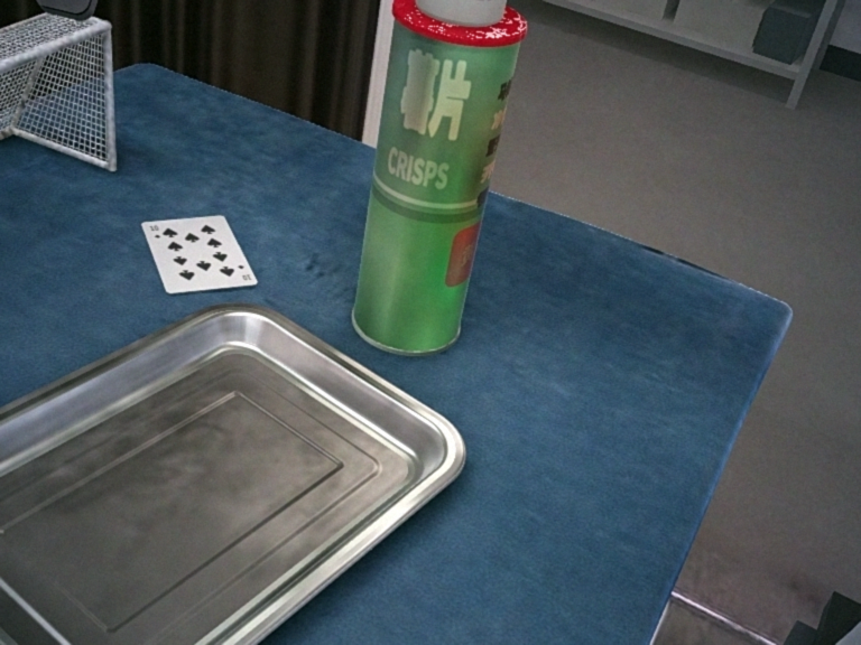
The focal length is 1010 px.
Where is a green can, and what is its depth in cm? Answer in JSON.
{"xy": [452, 96], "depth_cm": 51.3}
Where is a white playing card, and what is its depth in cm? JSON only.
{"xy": [203, 253], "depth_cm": 66.0}
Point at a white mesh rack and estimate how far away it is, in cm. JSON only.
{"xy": [72, 38], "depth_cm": 64.2}
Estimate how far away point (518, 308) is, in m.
0.670
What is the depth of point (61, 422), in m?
0.510
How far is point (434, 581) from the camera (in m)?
0.473
